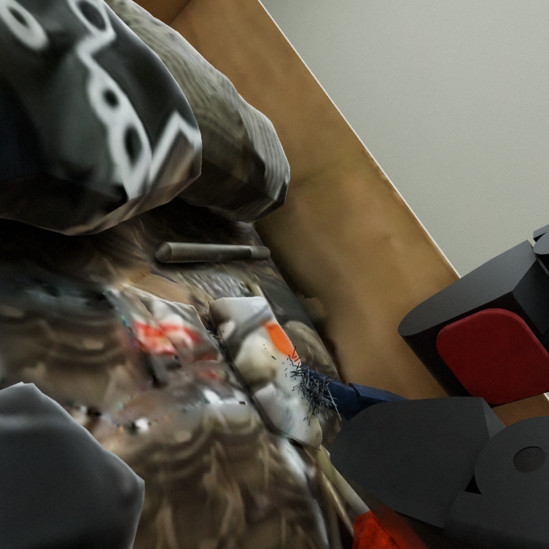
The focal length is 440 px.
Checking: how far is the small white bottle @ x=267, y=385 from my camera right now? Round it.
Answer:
14 centimetres
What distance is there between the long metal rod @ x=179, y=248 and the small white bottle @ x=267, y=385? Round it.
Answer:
6 centimetres
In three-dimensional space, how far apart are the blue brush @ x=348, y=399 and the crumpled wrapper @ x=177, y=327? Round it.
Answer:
7 centimetres
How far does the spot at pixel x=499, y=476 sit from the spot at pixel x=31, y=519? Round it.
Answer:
8 centimetres
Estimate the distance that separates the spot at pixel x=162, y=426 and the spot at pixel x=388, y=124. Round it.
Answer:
199 centimetres
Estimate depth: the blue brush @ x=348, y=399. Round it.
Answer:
15 centimetres
